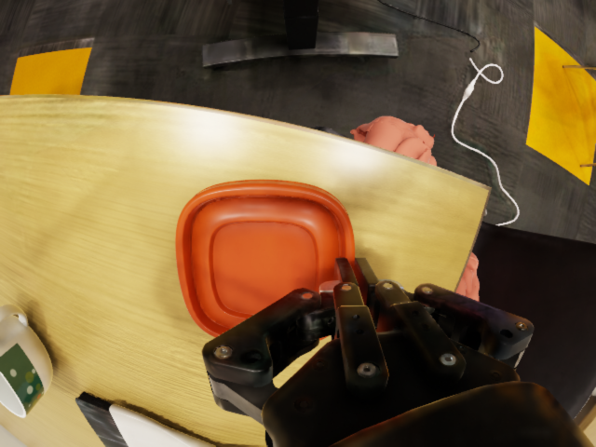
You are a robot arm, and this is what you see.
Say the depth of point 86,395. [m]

approx. 0.238 m

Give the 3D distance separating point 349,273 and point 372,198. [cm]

approx. 7.0 cm

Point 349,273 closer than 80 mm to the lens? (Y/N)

N

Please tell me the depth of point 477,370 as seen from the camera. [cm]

approx. 6.8 cm

